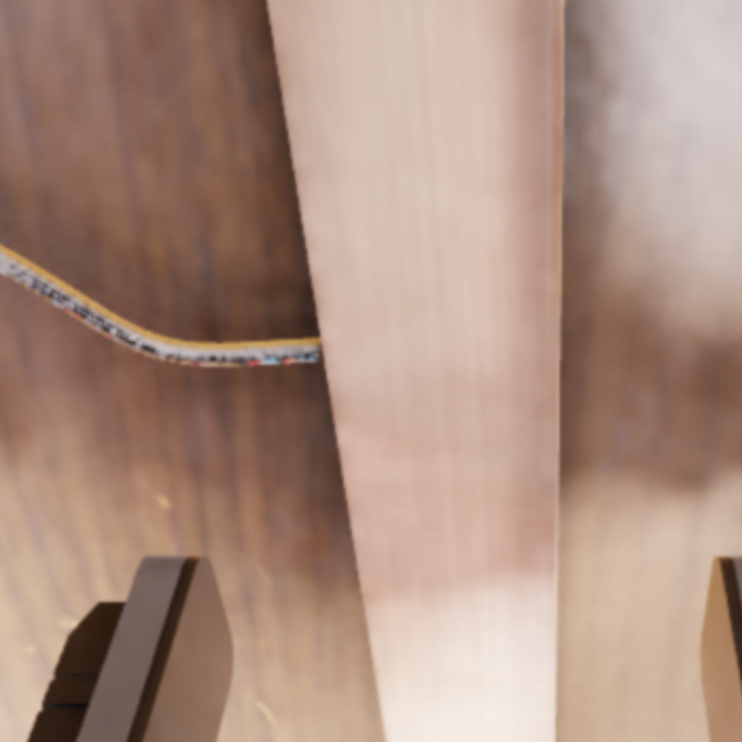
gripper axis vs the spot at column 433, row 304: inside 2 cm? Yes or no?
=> no
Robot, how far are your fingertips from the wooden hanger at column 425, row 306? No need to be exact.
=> 4 cm
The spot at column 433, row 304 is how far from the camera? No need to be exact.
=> 13 cm
